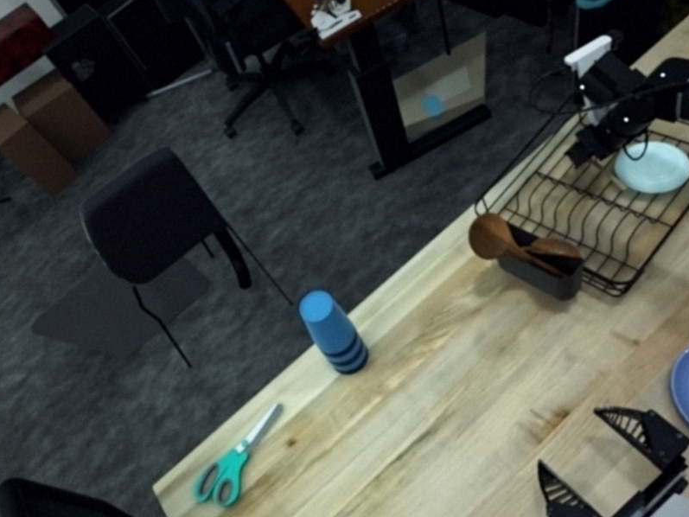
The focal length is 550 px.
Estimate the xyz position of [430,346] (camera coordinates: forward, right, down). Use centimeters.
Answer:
(100.4, 15.4, 15.8)

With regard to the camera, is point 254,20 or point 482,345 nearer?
point 482,345

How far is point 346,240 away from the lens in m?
2.275

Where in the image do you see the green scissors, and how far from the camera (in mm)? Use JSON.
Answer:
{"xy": [231, 468], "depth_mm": 971}

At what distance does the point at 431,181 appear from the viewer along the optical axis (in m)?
2.318

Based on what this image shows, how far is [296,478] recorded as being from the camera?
0.939 meters

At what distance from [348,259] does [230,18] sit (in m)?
1.062

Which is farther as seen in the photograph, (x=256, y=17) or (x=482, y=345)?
(x=256, y=17)

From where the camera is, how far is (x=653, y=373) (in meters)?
0.878

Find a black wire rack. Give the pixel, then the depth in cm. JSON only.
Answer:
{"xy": [637, 275], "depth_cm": 87.0}

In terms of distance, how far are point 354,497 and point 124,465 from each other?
1.420m

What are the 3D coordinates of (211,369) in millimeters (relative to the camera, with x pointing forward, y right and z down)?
(2115, -515, 429)

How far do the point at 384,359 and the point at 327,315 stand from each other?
0.208m

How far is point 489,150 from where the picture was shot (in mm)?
2323

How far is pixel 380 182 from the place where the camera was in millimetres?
2395

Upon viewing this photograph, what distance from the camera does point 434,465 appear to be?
891mm

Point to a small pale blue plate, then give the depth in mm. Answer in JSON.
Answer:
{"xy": [665, 161], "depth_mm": 1036}

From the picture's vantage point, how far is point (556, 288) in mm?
908

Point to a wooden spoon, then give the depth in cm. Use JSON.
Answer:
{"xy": [500, 242], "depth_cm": 88.5}

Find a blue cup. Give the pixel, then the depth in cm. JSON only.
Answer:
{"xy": [317, 315], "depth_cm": 86.6}

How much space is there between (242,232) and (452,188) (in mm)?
936

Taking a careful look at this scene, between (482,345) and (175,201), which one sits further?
(175,201)
